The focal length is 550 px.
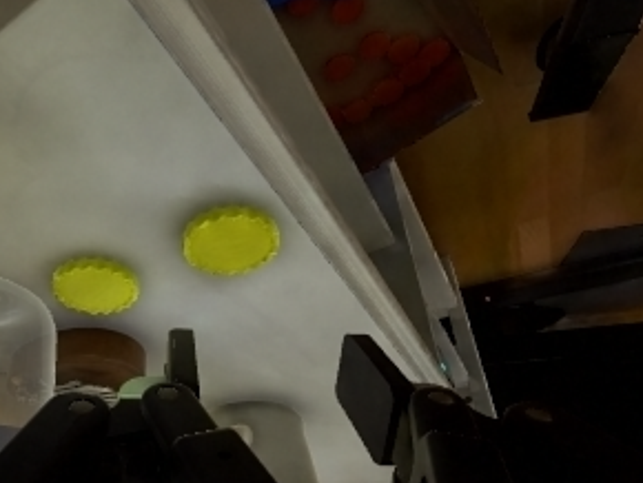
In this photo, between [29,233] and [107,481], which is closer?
[107,481]

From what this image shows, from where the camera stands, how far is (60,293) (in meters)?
0.189

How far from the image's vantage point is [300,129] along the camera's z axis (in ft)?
1.926

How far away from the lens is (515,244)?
1385mm

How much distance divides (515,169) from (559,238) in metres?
0.292

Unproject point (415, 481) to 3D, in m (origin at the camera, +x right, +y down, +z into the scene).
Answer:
(0.017, 0.046, 0.107)

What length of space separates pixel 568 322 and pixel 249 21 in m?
1.511

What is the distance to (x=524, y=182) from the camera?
121.5cm

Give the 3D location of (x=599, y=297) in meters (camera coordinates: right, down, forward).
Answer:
(0.669, 0.172, 1.643)

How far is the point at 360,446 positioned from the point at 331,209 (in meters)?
0.265

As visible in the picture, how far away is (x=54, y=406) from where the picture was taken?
98mm

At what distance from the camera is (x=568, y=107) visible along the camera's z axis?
90.1 centimetres

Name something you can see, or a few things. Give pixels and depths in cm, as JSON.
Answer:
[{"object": "long black bar", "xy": [539, 286], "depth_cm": 147.3}, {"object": "yellow disc", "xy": [238, 235], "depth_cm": 18.1}]

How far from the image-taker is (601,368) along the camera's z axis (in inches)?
62.77

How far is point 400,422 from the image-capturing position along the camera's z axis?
13.4 centimetres

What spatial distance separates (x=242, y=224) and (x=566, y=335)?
1620 millimetres

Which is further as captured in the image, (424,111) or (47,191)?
(424,111)
